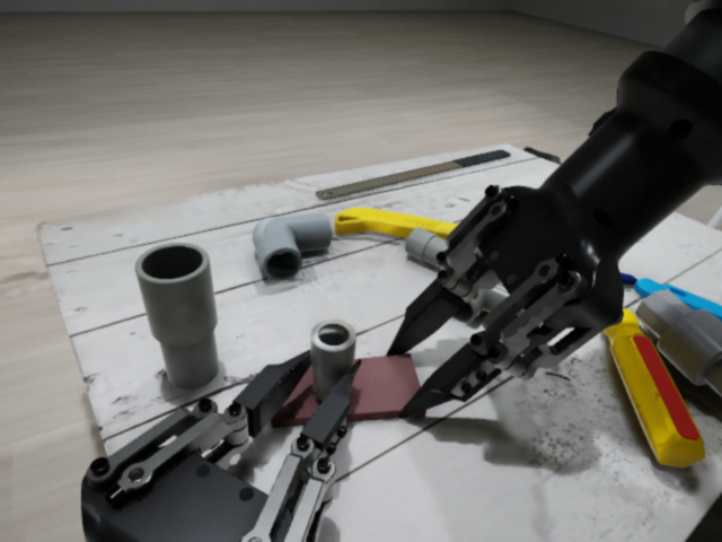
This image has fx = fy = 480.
Operator: which one is more distant the point at column 524, row 232 or the saw blade located at column 472, row 159
Robot: the saw blade located at column 472, row 159
Operator: Let me know the depth of the gray pipe fitting located at column 342, row 339.
Robot: 9.9 in
Operator: Estimate the camera's range to the gray pipe elbow located at column 311, row 232.
Robot: 14.5 in
Operator: How far is the point at column 254, row 408 from where the picture was taken?
Robot: 8.4 in
Operator: what depth is the point at column 124, row 89 at
Robot: 53.2 in
Operator: Is the point at column 296, row 455 farther from the camera than the point at column 6, row 112?
Robot: no
